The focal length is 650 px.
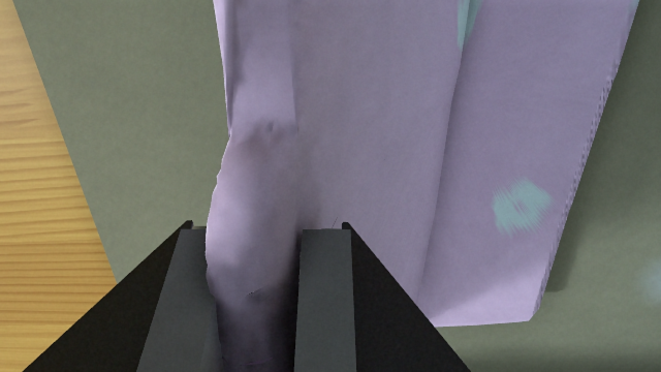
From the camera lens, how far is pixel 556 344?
22.8 cm

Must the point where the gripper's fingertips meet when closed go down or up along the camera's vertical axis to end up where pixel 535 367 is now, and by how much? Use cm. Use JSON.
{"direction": "down", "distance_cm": 4.9}

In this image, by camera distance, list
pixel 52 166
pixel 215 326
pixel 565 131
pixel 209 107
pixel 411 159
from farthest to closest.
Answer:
pixel 52 166 > pixel 209 107 > pixel 565 131 > pixel 411 159 > pixel 215 326

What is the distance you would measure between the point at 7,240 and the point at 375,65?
0.193 m

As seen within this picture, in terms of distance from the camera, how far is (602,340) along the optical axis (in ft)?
0.736

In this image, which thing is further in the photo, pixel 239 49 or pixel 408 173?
pixel 408 173

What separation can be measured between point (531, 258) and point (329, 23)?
13.1 centimetres

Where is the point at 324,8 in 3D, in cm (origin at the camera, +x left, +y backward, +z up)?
(0.1, -8.3, 2.3)

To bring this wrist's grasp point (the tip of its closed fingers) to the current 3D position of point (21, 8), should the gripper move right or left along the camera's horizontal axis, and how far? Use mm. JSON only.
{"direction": "left", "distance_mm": 83}

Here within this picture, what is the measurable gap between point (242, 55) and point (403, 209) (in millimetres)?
82

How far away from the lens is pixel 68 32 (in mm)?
193

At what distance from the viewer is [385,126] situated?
12.3 cm

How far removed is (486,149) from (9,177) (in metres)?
0.166

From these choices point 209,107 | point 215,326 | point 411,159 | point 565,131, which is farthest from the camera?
point 209,107

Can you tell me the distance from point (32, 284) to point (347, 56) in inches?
8.28

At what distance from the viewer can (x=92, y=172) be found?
21.9cm

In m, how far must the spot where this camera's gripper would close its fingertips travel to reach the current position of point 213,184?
0.132

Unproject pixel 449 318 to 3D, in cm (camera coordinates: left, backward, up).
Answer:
(-3.7, -20.1, -4.1)

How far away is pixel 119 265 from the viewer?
9.45 inches

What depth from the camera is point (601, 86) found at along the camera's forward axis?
0.164m

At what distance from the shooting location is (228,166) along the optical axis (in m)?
0.069

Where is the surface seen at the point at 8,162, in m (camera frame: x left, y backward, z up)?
(0.112, -0.226, 0.008)

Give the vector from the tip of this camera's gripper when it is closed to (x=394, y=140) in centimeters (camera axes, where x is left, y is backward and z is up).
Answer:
(-2.1, -4.2, 2.6)

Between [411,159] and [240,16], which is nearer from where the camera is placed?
[240,16]

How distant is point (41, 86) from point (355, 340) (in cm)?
17.7

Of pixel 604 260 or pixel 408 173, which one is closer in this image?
pixel 408 173

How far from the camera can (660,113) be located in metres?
0.178
